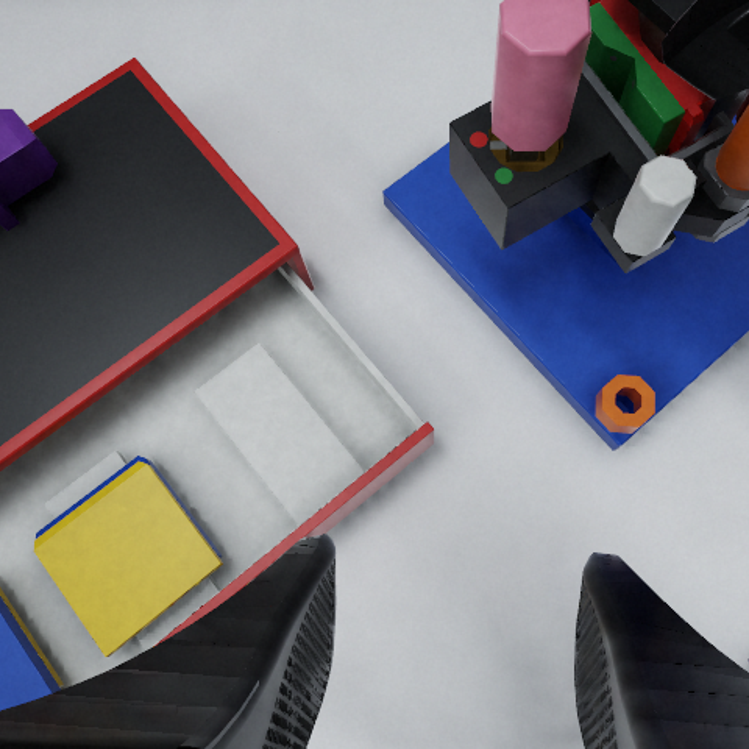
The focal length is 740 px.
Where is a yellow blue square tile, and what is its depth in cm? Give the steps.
Pixel: (89, 554)
Edge pixels: (83, 502), (165, 611)
Apparent size = sqrt((165 - 83)**2 + (611 - 502)**2) = 136 px
Actual size ~ 5.0 cm
Distance from the camera = focal length * actual size / apparent size = 740 * 5.0 / 136 = 27.2 cm
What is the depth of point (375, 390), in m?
0.296
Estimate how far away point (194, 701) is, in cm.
6.7
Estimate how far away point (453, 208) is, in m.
0.313
